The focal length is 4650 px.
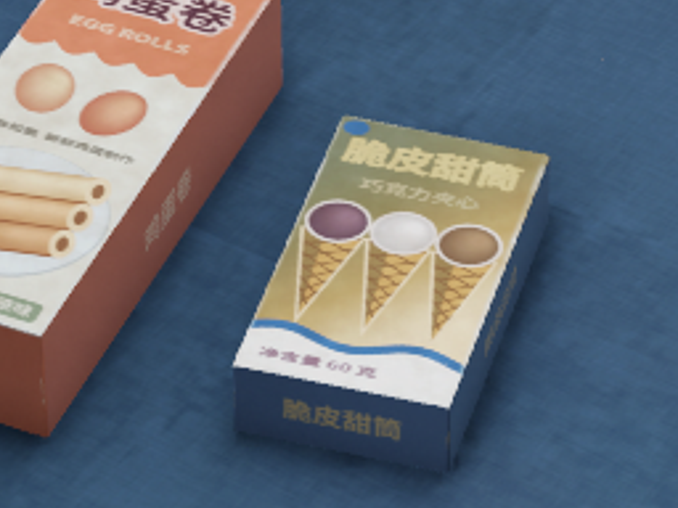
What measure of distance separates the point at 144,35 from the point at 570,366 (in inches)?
8.64

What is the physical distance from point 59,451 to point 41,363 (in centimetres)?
4.1

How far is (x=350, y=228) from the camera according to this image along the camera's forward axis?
70.45 inches

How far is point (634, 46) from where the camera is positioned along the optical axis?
75.79 inches

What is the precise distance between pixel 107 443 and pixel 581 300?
19.8 centimetres

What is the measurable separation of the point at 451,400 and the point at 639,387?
0.300 ft

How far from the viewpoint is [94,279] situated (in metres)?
1.755

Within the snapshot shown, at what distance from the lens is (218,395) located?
1.773 m

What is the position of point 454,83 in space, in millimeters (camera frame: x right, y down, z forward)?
(47, -70, 1908)

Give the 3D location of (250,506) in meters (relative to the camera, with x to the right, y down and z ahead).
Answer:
(-0.033, 0.094, 1.729)

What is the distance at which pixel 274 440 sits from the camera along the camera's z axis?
1.755m

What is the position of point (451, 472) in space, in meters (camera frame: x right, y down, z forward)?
(0.042, 0.082, 1.742)

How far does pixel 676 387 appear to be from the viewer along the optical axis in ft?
5.824

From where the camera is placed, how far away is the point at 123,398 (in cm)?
177.2

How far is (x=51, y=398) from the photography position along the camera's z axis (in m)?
1.746

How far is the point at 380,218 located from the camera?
5.885 ft
